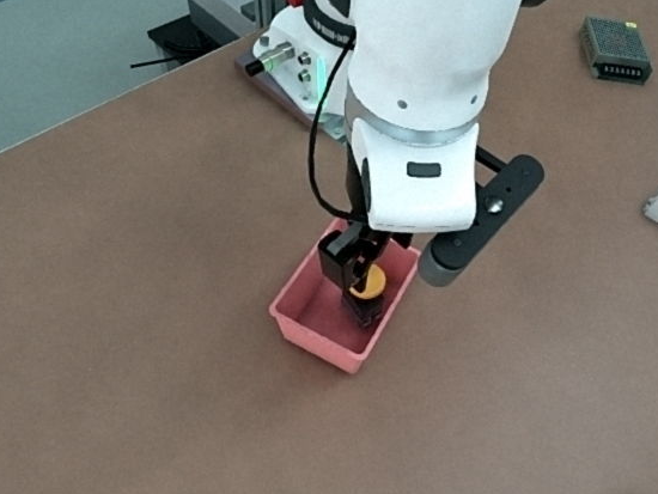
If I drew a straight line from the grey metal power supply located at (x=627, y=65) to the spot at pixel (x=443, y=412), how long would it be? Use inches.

27.7 inches

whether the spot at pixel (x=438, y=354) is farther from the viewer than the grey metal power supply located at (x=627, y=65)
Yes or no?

no

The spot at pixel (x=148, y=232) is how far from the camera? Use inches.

27.1 inches

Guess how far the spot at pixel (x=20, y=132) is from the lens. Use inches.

68.7 inches

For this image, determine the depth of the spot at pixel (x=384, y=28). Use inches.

10.3 inches

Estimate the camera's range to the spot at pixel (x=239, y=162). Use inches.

29.6 inches

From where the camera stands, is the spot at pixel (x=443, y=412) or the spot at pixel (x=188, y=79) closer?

the spot at pixel (x=443, y=412)

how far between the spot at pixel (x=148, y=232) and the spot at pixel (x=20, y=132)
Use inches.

50.7 inches

